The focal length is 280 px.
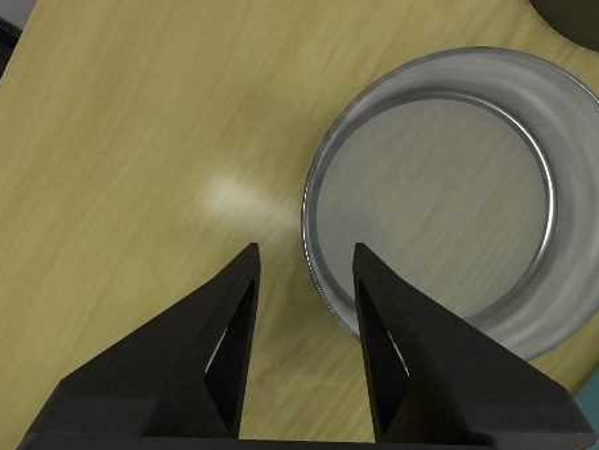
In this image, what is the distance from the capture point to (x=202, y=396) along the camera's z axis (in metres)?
0.060

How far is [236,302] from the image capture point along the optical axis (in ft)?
0.275

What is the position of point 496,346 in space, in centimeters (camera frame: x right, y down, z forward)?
(3.8, 2.3, 5.4)

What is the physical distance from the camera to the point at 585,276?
0.460 ft

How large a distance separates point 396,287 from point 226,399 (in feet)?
0.209

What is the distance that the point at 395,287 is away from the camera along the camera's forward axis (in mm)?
77

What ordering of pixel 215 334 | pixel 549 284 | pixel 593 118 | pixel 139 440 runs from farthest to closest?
1. pixel 549 284
2. pixel 593 118
3. pixel 215 334
4. pixel 139 440

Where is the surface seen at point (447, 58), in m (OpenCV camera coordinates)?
(0.063, -0.071, 0.125)

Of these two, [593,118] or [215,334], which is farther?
[593,118]

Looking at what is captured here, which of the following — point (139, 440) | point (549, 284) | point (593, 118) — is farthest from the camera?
point (549, 284)

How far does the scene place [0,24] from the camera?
33.8cm

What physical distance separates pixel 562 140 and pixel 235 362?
186 mm

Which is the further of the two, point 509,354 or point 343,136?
point 343,136

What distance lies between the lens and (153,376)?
0.154 feet

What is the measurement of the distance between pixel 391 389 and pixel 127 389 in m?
0.076

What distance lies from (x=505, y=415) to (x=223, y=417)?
77 millimetres

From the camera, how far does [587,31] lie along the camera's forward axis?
0.148m

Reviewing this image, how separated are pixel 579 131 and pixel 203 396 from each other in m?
0.189

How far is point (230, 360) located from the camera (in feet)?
0.308

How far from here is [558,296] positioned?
0.147 m

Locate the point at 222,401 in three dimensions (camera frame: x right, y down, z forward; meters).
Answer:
(-0.025, 0.056, 0.088)

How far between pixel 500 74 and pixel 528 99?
22 mm
